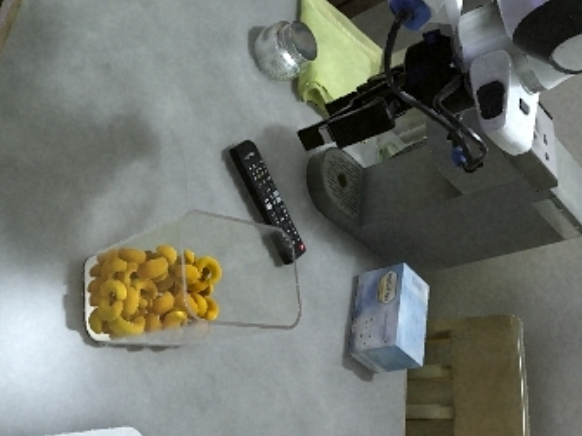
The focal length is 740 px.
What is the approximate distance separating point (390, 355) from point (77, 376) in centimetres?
47.3

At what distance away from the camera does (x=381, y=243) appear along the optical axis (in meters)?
1.128

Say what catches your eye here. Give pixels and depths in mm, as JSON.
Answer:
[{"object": "black remote control", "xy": [255, 185], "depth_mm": 944}, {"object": "clear storage container", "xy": [118, 286], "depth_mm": 681}, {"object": "blue tea box", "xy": [404, 307], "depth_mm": 1037}, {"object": "silver round jar", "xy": [271, 63], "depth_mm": 1047}]

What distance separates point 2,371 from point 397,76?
0.453m

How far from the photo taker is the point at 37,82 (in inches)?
29.33

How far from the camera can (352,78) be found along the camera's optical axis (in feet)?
3.945

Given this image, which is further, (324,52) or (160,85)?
(324,52)

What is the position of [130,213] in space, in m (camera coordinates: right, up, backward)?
(-0.174, 0.005, -0.798)

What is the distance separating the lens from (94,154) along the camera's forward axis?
779 millimetres

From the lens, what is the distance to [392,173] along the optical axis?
3.625 ft

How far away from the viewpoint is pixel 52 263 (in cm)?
70.3

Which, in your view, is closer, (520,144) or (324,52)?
(520,144)

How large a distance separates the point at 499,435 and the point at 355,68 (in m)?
0.600

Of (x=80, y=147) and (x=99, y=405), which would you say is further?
(x=80, y=147)

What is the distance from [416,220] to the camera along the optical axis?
106.5 cm

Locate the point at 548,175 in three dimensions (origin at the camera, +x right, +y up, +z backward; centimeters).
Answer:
(31.3, 5.2, -94.1)

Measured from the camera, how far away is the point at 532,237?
1.068m

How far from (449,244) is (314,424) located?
0.341 metres
